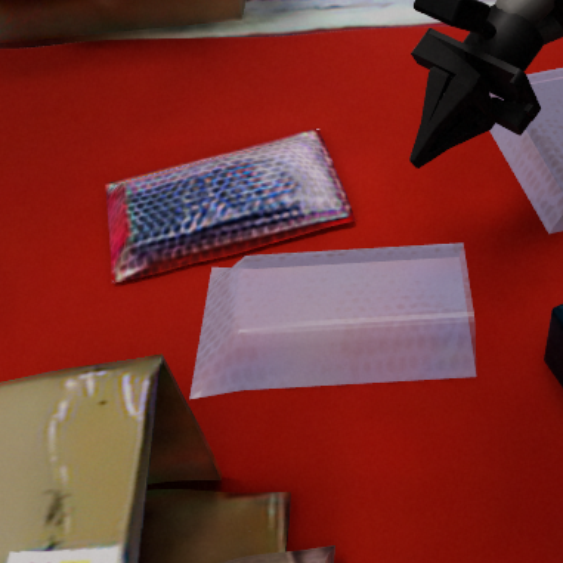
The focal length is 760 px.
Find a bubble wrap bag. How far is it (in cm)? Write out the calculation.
Pixel: (361, 333)
Opposite edges: (201, 328), (472, 307)
Size in pixels = √((472 − 201)² + (328 − 307)²) = 272 px
True size ≈ 23.5 cm
Distance = focal length × true size ÷ size in pixels = 760 × 23.5 ÷ 272 = 65.7 cm
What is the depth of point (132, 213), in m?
0.741
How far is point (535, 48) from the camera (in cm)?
63.0
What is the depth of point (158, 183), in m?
0.773
